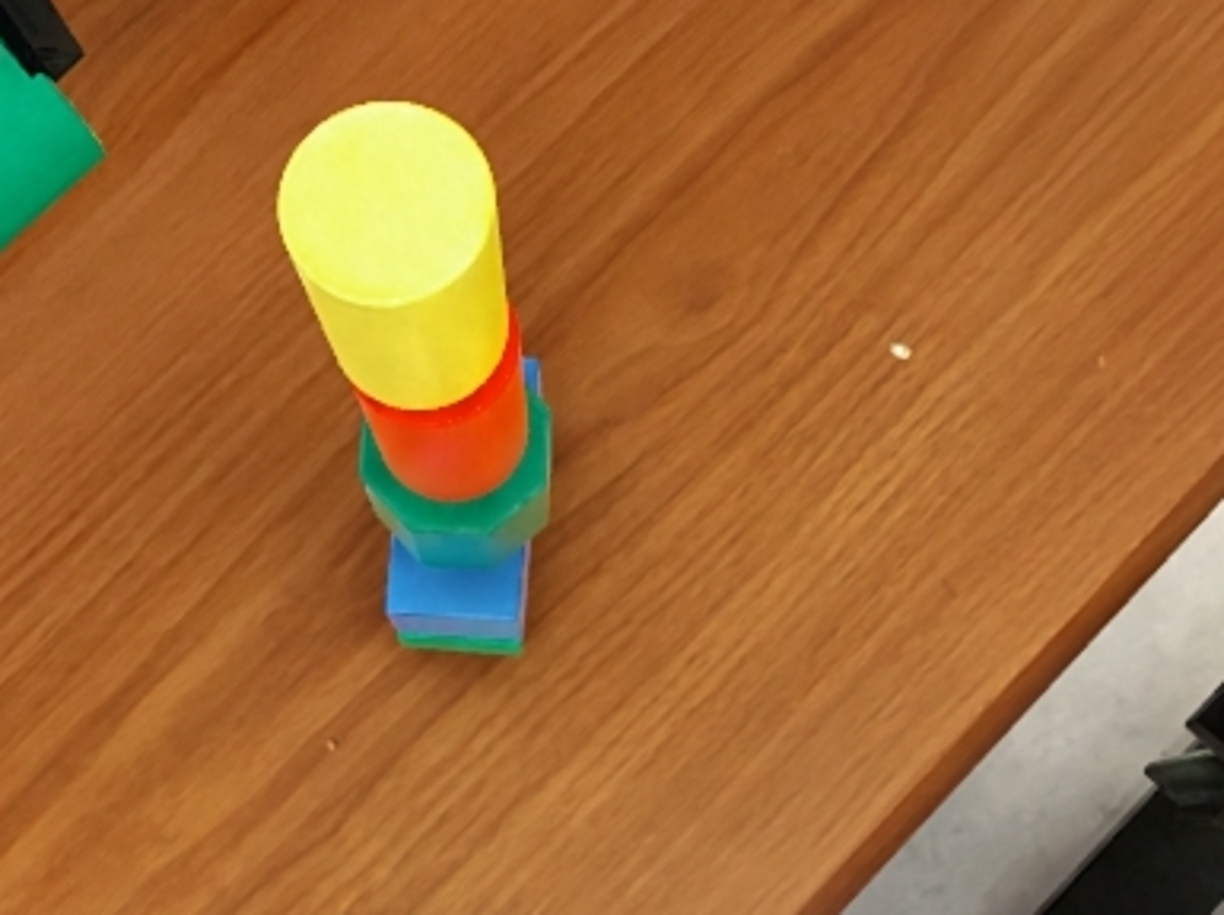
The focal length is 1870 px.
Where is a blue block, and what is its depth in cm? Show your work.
Location: (433, 589)
Endpoints: (388, 582), (526, 591)
Span in pixels = sqrt((526 - 388)^2 + (591 - 582)^2) = 138 px
Real span: about 3.0 cm
Distance = focal length * real span / span in pixels = 1870 * 3.0 / 138 = 40.7 cm
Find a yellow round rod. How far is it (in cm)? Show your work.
Location: (354, 223)
Endpoints: (308, 297), (495, 213)
Span in pixels = sqrt((495 - 308)^2 + (297 - 213)^2) = 205 px
Real span: about 3.0 cm
Distance = focal length * real span / span in pixels = 1870 * 3.0 / 205 = 27.4 cm
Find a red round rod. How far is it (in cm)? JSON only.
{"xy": [468, 427], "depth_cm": 31.5}
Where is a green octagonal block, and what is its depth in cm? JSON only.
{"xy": [405, 516], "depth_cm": 36.8}
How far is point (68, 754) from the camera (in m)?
0.45
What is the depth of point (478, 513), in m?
0.37
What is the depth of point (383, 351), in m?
0.28
